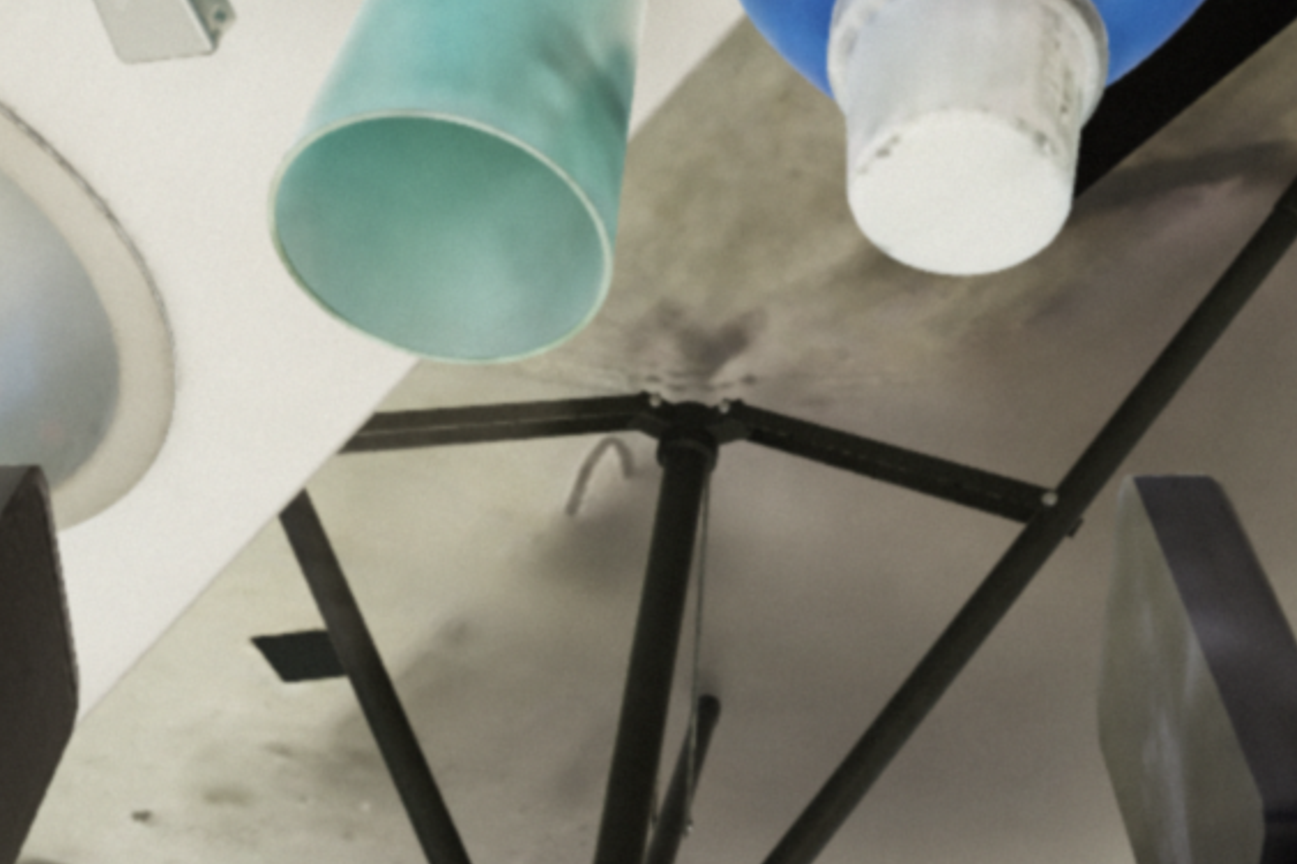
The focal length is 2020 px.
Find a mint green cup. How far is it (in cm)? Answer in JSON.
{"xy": [395, 190], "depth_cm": 30.1}
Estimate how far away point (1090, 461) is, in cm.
85.5
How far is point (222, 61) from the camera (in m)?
0.34
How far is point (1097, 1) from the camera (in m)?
0.18
